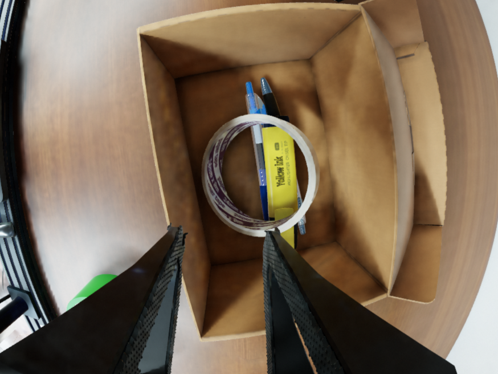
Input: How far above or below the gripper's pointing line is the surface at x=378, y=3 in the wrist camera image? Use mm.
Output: 113 millimetres up
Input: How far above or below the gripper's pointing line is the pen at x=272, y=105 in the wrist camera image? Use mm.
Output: 27 millimetres up
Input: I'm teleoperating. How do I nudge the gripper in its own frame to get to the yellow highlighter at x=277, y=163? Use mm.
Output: 40 millimetres right, 14 millimetres down, 101 millimetres forward
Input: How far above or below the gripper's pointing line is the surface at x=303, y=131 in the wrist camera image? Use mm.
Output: 3 millimetres up
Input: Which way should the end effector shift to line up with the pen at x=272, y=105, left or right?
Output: right
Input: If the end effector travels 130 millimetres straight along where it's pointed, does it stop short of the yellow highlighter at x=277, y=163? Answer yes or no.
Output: no
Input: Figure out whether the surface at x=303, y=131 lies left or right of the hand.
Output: right
